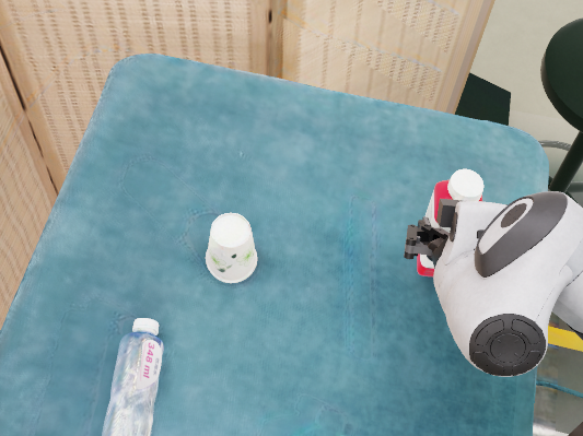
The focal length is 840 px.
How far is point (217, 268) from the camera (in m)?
1.148
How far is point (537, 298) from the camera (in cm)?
75.6
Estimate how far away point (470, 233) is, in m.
0.877
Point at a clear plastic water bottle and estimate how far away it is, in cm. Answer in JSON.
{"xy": [140, 358], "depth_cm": 103.5}
